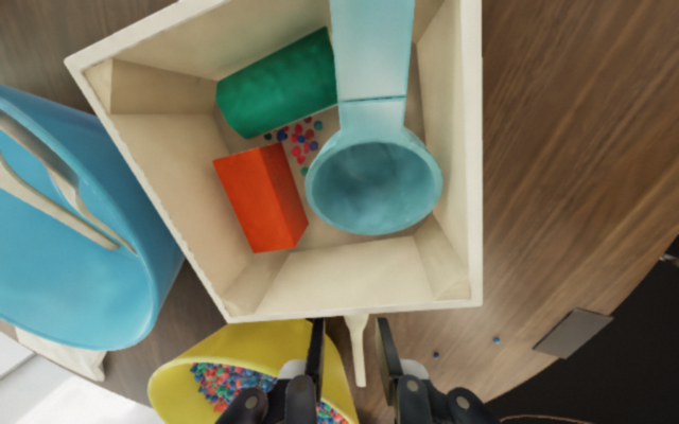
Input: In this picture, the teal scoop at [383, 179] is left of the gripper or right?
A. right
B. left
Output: A
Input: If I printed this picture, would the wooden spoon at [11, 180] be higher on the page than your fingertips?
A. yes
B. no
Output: A
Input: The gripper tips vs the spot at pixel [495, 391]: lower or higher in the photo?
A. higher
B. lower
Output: A
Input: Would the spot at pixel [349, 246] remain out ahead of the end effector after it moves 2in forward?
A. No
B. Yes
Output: A
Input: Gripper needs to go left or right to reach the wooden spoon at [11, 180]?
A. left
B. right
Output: A
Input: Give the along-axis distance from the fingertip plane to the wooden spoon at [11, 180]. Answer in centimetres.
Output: 0.8cm
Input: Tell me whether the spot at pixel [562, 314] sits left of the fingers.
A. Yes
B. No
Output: B
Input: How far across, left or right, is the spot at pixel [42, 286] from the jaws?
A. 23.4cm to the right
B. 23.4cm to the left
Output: B
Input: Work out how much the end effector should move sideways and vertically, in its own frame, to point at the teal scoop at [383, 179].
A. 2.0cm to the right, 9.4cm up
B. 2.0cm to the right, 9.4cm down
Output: A
